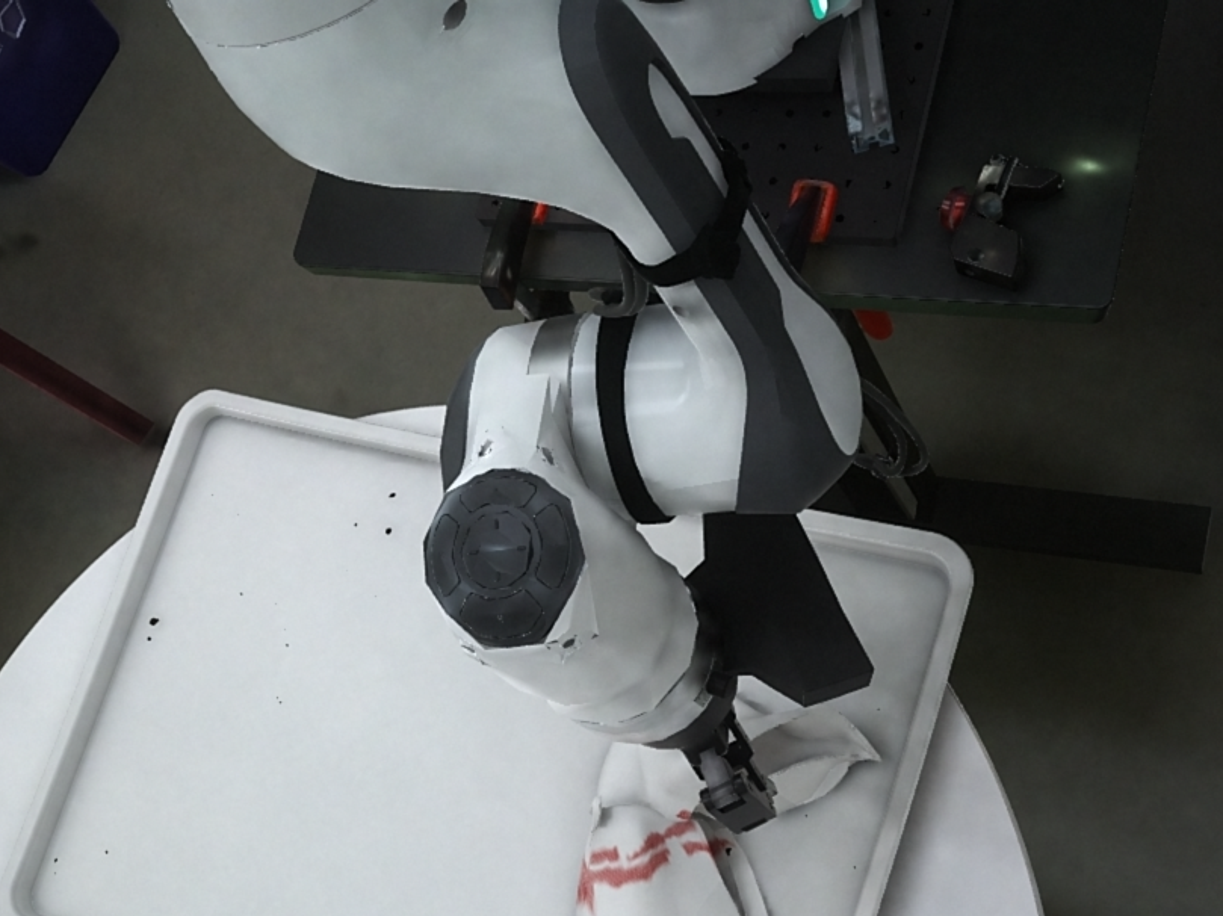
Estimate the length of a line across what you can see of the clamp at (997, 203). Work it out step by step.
Actual span ≈ 7.8 cm
Opposite edges: (964, 276), (1017, 160)
Apparent span = √((1017 - 964)² + (276 - 160)²) = 128 px
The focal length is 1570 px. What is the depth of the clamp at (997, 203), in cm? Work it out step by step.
Distance from the camera = focal length × actual span / apparent span = 1570 × 7.8 / 128 = 95.7 cm
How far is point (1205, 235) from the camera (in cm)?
172.9
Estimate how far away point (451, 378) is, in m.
2.079
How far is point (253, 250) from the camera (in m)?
2.282
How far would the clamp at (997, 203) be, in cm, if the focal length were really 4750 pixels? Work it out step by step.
Distance from the camera = focal length × actual span / apparent span = 4750 × 7.8 / 128 = 289.5 cm
